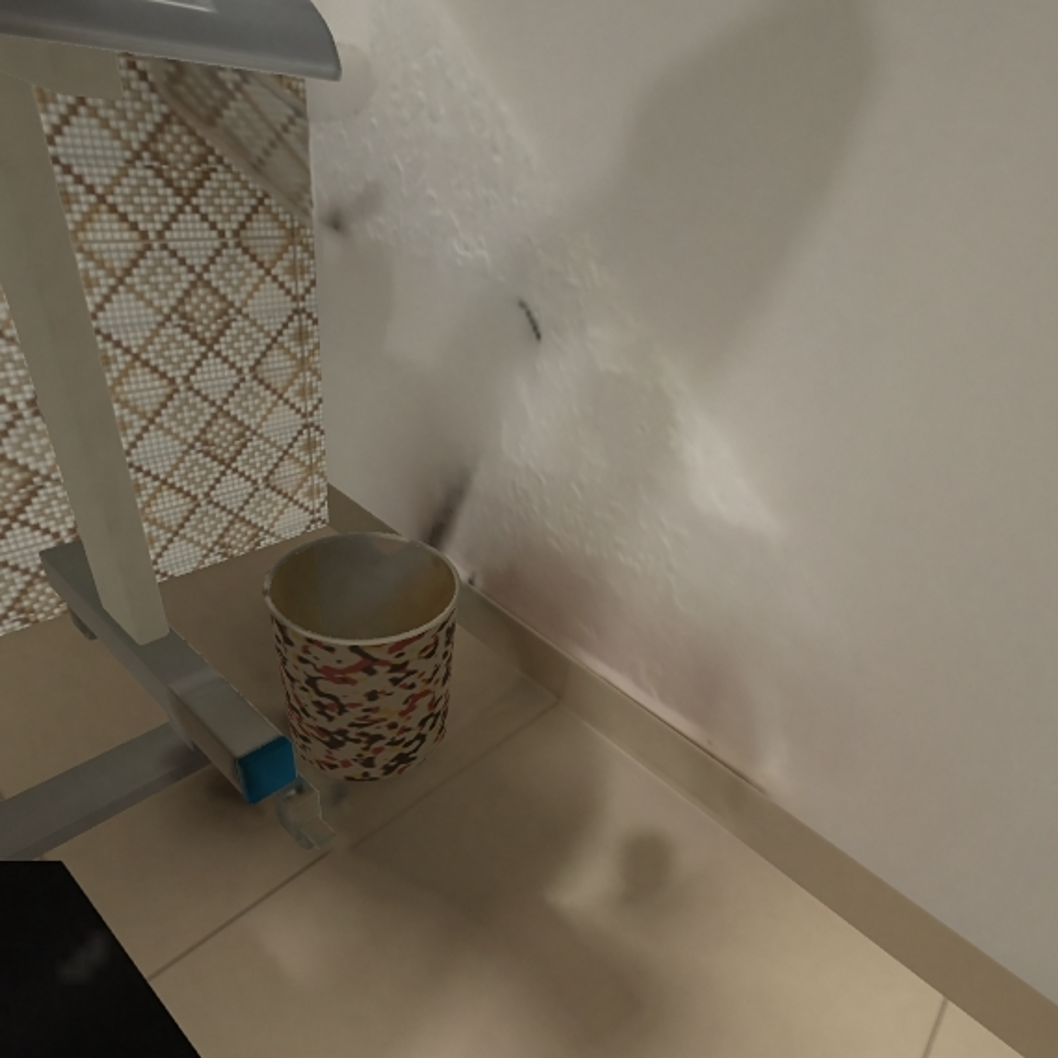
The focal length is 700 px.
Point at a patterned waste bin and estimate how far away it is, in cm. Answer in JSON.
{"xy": [391, 661], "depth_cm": 80.4}
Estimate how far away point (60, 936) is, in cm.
49.2
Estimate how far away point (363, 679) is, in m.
0.807
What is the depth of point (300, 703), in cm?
85.2
